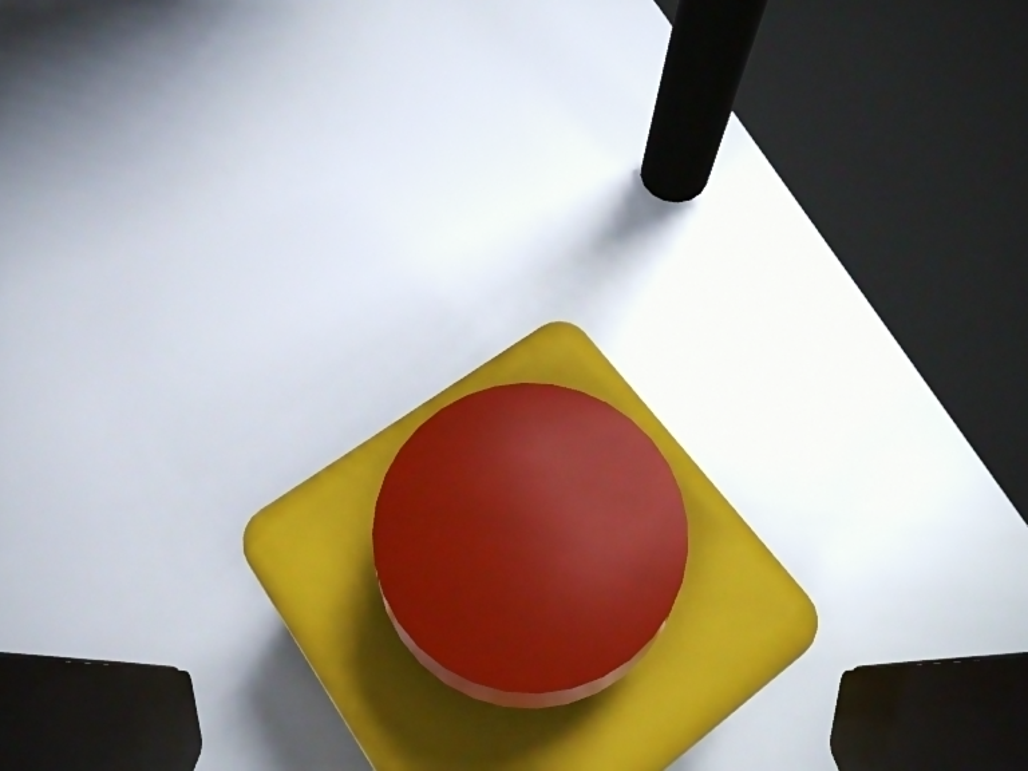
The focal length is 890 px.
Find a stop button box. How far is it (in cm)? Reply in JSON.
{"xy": [621, 564], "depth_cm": 11.0}
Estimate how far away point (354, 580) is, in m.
0.14
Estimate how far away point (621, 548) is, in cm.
11.0
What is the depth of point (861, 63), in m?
1.23
